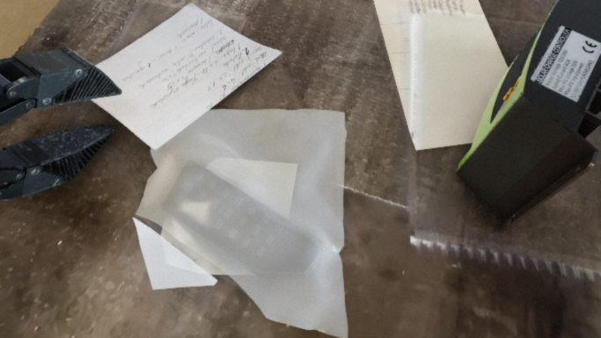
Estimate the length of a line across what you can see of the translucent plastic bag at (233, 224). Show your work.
Real size ≈ 14.3 cm
Endpoints: (134, 224), (343, 224)
Size in the image = 343 - 134 = 209 px
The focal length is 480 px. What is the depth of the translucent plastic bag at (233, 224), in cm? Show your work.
Distance = focal length * real size / size in the image = 480 * 14.3 / 209 = 32.8 cm
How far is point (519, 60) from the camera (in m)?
0.345
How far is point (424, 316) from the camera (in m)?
0.301
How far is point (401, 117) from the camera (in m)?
0.383
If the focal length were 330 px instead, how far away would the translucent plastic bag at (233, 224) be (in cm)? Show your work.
Distance = focal length * real size / size in the image = 330 * 14.3 / 209 = 22.6 cm
